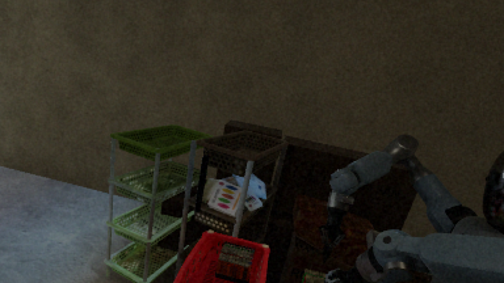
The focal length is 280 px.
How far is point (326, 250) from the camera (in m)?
0.998
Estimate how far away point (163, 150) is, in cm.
130.8
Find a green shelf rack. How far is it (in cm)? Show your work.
Pixel: (147, 142)
Endpoints: (121, 274), (164, 126)
Size in the image = √((164 − 121)² + (274 − 126)²) = 154 px
Actual size ≈ 90.1 cm
Distance = focal length × actual size ÷ size in the image = 280 × 90.1 ÷ 154 = 163.8 cm
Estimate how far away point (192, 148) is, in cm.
122.9
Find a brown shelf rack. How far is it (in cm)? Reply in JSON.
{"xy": [227, 152], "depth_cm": 113.1}
